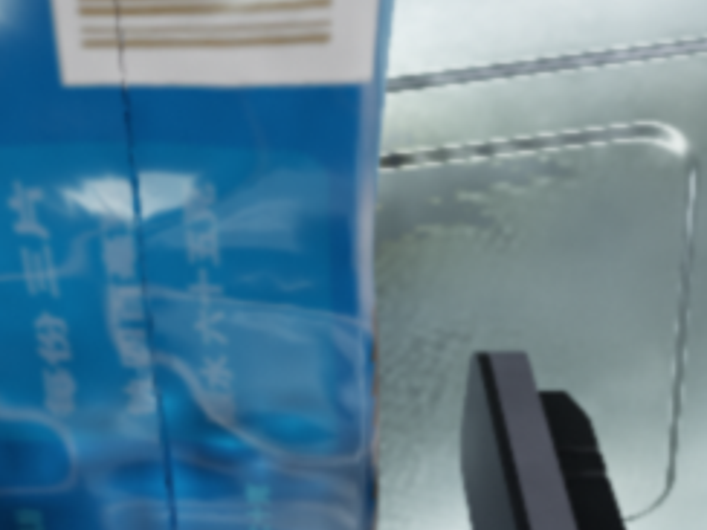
Between pixel (x=459, y=505) and pixel (x=502, y=195), the one that comes first in depth is pixel (x=502, y=195).
Between pixel (x=656, y=360) and pixel (x=259, y=85), the one that comes first in depth is pixel (x=259, y=85).
Straight-line distance, pixel (x=502, y=195) to pixel (x=656, y=360): 4.4 cm.
The distance between the lens and pixel (x=494, y=99) is 16.4 cm.
Along the camera's viewing axis, pixel (x=537, y=146) is 16.7 cm out.
In camera coordinates, pixel (x=705, y=317) has a depth of 18.6 cm.
The vector from pixel (x=705, y=317) to pixel (x=259, y=85) has a length of 12.0 cm.
